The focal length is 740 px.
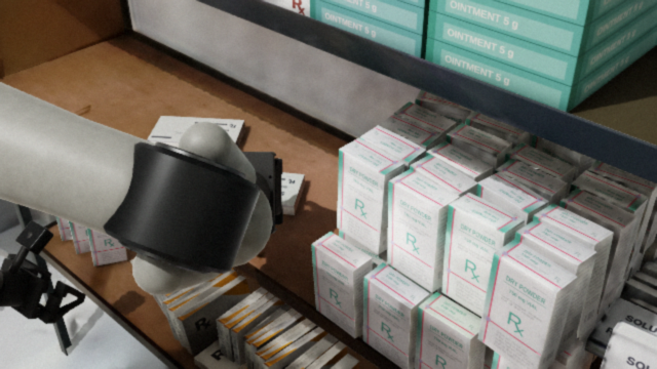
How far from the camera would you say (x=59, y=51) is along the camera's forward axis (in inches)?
57.84

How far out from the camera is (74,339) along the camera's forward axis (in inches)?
71.64

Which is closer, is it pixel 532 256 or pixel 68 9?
pixel 532 256

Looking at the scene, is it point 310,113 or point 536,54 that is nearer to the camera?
point 536,54

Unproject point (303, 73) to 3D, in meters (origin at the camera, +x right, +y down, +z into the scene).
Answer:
(-0.042, -0.188, 1.239)

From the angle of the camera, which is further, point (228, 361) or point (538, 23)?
point (228, 361)

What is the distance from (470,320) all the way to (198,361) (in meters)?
0.679

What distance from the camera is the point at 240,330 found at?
1.229 meters

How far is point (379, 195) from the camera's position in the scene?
0.766 m

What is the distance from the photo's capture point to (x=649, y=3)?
573 millimetres

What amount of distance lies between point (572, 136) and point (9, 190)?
1.271 feet

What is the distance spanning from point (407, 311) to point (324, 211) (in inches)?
12.98

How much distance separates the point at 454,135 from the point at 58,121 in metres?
0.460

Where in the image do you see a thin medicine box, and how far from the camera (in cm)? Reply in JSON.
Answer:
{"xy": [221, 336], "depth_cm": 126.3}

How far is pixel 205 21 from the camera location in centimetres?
136.8

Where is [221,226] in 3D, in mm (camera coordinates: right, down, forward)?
(-66, 26, 455)

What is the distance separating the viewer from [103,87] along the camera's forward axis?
4.497 feet

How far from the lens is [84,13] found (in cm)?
147.7
